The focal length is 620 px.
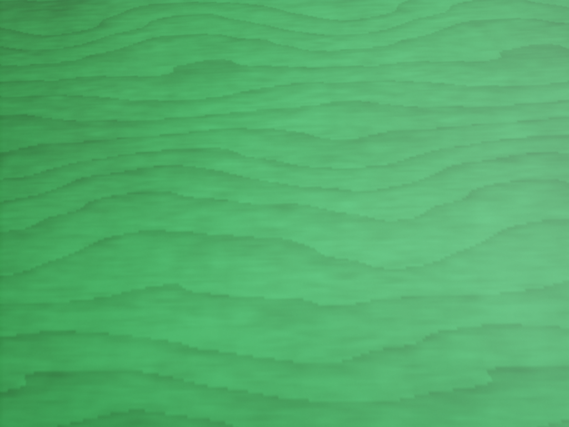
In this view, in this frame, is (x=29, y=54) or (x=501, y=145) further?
(x=29, y=54)

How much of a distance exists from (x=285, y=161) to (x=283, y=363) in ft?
0.120

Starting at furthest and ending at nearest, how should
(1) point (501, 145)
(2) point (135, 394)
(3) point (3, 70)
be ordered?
(3) point (3, 70) > (1) point (501, 145) > (2) point (135, 394)

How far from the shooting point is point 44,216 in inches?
4.09

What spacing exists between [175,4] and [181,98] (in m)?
0.030

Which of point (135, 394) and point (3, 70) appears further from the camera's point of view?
point (3, 70)

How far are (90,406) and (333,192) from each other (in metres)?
0.049

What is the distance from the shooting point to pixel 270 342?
0.286 feet

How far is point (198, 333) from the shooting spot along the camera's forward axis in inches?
3.50

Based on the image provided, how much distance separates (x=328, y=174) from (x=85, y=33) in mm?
66

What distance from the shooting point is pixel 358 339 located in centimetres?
8.7

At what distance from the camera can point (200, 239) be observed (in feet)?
0.323

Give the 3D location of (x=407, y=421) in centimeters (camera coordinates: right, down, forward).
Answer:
(1.6, 2.7, 7.9)

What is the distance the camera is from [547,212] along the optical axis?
0.097 meters

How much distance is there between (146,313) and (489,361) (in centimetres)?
4.9

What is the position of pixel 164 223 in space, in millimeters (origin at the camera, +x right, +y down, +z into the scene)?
(-20, 2, 101)

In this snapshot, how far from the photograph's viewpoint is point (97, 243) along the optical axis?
100 millimetres

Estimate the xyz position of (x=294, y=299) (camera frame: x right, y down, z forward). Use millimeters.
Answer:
(1, 13, 91)

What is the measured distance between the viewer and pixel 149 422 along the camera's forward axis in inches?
3.22

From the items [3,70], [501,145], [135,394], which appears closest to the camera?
[135,394]

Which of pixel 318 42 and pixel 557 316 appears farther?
pixel 318 42

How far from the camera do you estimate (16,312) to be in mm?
93
